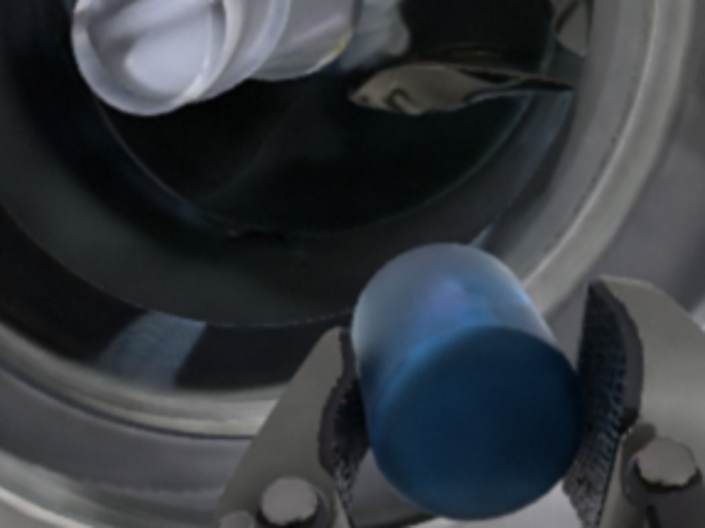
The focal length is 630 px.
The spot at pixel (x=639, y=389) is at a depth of 7.9 centimeters.
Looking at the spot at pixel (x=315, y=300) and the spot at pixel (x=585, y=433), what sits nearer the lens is the spot at pixel (x=585, y=433).
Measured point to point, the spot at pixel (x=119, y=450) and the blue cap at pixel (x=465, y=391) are 23.3 centimeters apart.
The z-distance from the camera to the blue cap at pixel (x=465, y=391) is 10.2 centimeters.
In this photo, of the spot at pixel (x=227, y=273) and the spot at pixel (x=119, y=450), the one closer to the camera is the spot at pixel (x=119, y=450).
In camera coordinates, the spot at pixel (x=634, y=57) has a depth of 20.7 centimeters.
